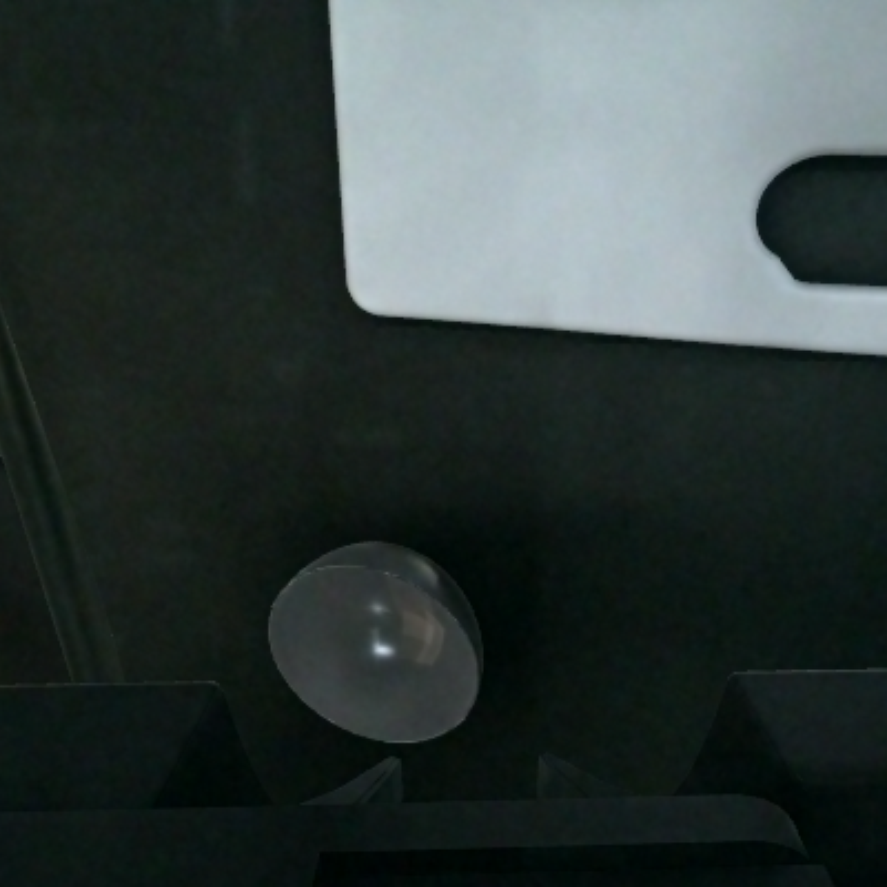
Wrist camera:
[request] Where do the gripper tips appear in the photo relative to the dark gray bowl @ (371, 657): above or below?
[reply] The gripper tips appear below the dark gray bowl @ (371, 657) in the photo.
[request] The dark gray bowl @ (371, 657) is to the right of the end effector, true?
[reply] No
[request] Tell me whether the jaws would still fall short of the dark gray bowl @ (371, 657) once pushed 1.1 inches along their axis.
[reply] Yes
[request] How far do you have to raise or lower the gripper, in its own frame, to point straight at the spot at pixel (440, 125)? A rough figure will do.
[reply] It's 0.13 metres up in the gripper's frame.
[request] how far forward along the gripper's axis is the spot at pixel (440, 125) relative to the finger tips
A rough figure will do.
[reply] 0.06 metres or so.
